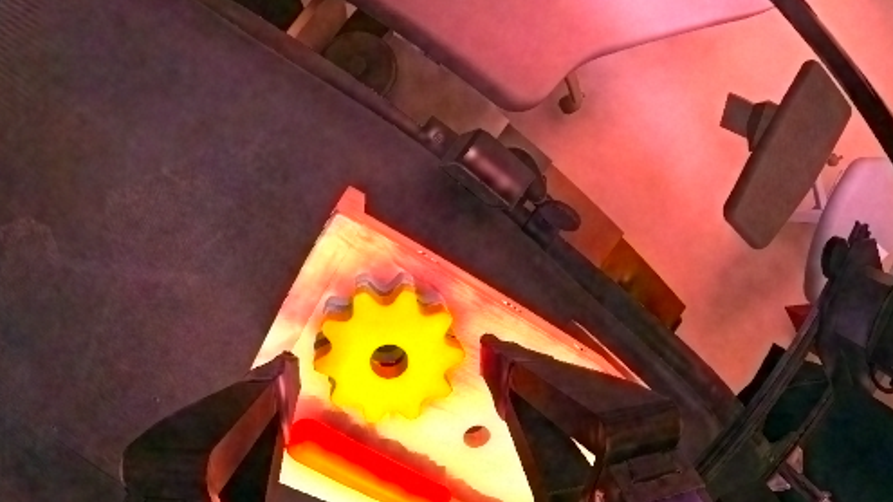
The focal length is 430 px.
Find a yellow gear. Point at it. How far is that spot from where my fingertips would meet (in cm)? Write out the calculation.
Where the fingertips would meet: at (389, 353), depth ~ 15.2 cm
Yellow gear: at (345, 338), depth ~ 14.8 cm
Forward = object depth - fingertip depth = 14.8 - 15.2 = -0.4 cm
Right of the fingertips ~ -1.5 cm
Down from the fingertips ~ -0.6 cm
Total distance = sqrt(forward**2 + right**2 + down**2) = sqrt((-0.4)**2 + (-1.5)**2 + (-0.6)**2) = 1.7 cm
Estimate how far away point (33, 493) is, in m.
0.346
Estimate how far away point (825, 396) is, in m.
0.389
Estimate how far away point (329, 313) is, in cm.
15.1
